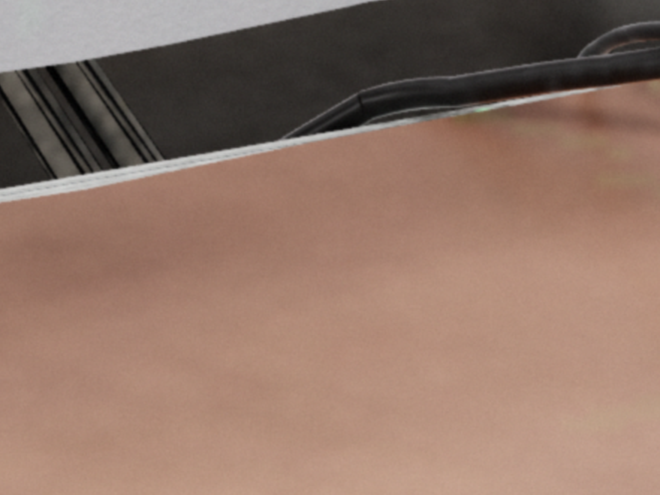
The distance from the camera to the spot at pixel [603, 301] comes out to 41 inches.
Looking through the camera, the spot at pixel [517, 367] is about 40 inches away.
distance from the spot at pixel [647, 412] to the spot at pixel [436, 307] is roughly 4 inches
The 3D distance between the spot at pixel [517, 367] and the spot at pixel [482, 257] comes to 3 inches.
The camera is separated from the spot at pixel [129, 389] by 40 inches.
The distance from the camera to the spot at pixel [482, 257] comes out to 42 inches.
